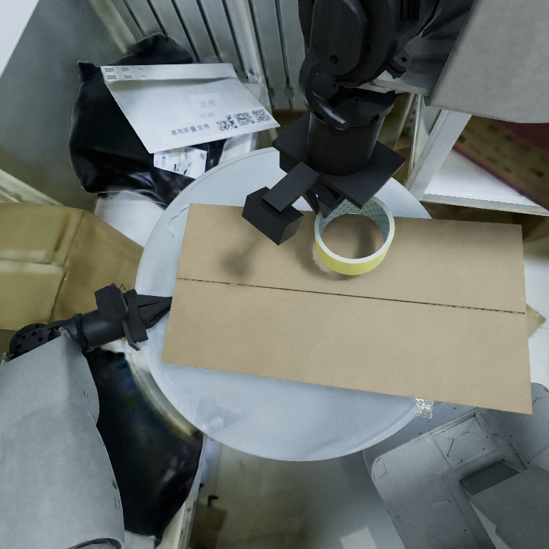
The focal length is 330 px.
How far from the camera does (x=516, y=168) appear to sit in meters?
0.71

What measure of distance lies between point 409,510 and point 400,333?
0.67m

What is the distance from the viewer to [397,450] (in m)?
0.85

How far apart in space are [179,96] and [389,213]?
0.71 metres

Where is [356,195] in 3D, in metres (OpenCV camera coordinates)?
(0.069, -0.067, 0.281)

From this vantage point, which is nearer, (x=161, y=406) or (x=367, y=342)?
(x=367, y=342)

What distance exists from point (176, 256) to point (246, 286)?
278 mm

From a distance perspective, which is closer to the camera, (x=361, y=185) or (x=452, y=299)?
(x=361, y=185)

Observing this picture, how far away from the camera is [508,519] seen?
0.58m

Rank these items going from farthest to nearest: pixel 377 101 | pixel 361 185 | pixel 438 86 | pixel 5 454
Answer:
pixel 5 454 → pixel 361 185 → pixel 377 101 → pixel 438 86

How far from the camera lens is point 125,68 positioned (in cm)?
81.9

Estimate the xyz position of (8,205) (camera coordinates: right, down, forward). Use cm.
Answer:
(-52.8, -13.7, 66.3)

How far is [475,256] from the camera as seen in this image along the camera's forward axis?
0.42 m

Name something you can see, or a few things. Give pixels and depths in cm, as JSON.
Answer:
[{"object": "white paper envelope", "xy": [179, 105], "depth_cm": 82.8}]

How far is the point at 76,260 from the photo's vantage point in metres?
0.62

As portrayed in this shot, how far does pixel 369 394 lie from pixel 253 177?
46.7 centimetres

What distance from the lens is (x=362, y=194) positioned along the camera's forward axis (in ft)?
0.92

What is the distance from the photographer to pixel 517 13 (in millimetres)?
156
